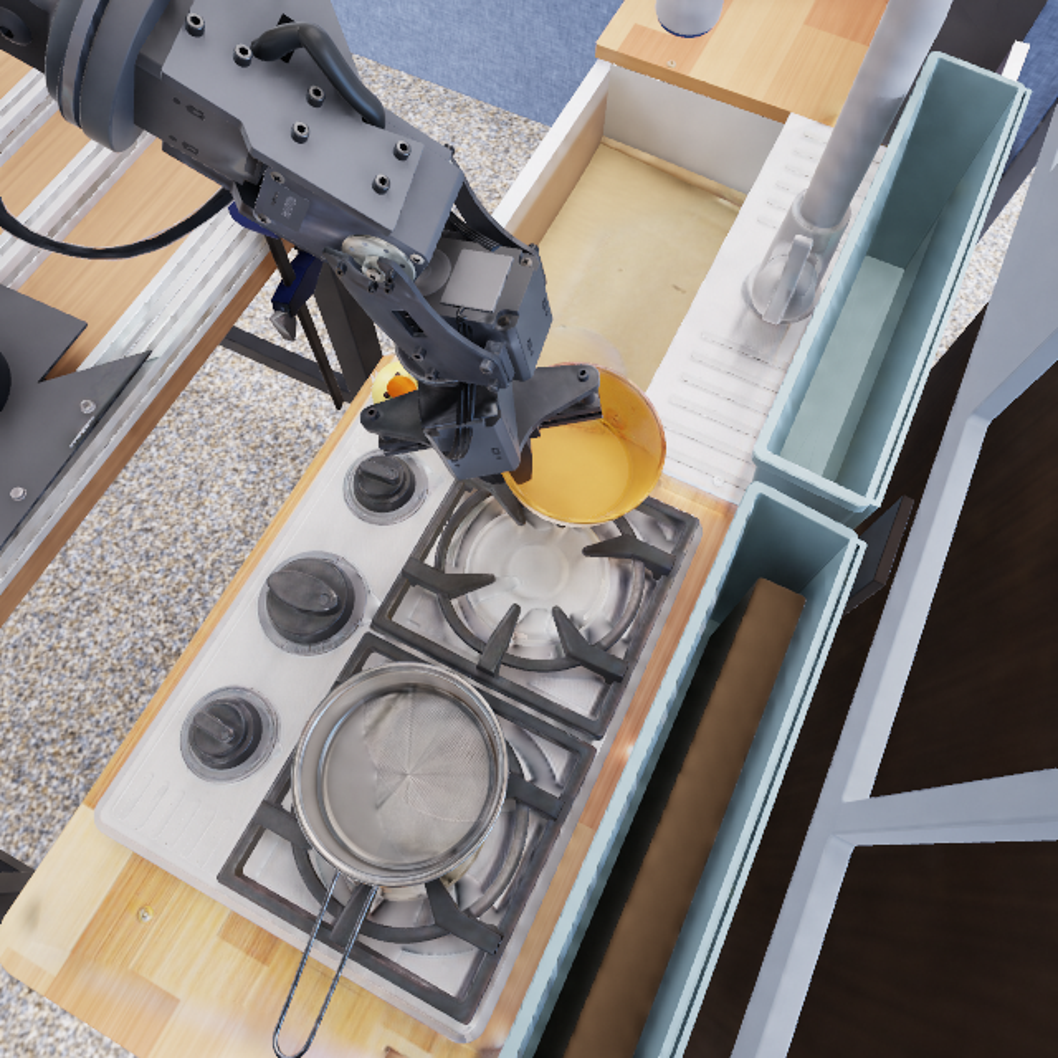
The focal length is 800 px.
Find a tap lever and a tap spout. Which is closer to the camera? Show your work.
Tap lever: at (787, 276), depth: about 44.2 cm
Tap spout: at (900, 48), depth: about 35.7 cm
Comparison: 35.7 < 44.2
Closer: tap spout
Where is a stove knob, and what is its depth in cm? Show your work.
Location: (238, 734)
Opposite edges: (201, 708), (250, 756)
Span in the image = sqrt((250 - 201)^2 + (756 - 708)^2) = 69 px
Actual span: about 3.5 cm
Distance from the camera = focal length * actual span / span in the image = 800 * 3.5 / 69 = 40.6 cm
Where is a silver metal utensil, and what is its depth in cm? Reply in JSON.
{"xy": [410, 782], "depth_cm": 38.3}
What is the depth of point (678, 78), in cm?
61.7
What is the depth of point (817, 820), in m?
0.199
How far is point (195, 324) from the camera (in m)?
0.513
